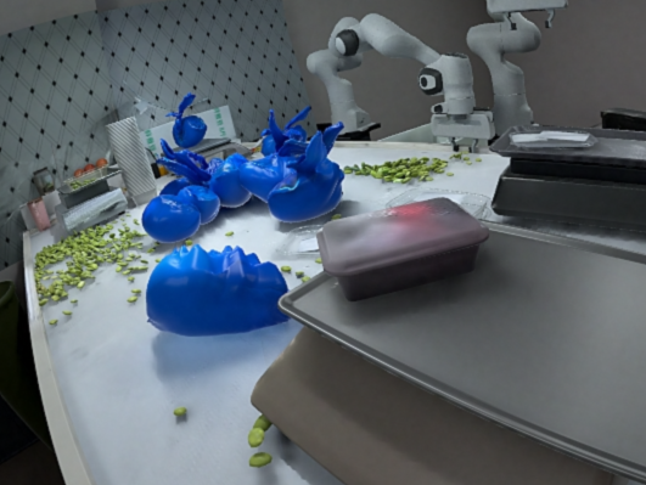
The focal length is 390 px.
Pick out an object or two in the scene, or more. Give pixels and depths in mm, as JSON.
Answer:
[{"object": "blue bag", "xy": [211, 207], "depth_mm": 907}, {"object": "dark grey scale", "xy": [641, 197], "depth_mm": 466}, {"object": "packed tub", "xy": [359, 251], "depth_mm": 320}]

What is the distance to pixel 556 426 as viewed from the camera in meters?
0.18

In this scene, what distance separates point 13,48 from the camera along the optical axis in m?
1.21

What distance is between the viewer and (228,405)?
0.40m

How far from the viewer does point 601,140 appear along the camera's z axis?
621mm

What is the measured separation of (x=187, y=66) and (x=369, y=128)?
1.04 m

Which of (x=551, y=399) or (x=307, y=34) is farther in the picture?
(x=307, y=34)

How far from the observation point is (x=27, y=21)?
1.21m

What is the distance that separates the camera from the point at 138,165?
1267 mm

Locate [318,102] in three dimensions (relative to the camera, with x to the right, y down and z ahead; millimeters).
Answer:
(-42, -988, 2654)

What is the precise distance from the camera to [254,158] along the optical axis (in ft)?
5.37

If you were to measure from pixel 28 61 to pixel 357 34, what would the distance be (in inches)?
56.92

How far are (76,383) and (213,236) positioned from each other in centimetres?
47.9

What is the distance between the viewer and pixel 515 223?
64.4 cm

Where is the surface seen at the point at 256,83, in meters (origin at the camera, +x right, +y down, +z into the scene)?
(-0.402, -0.931, 2.150)

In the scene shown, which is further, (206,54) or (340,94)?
(206,54)

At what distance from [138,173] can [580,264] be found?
53.05 inches

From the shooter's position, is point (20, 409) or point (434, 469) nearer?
point (434, 469)
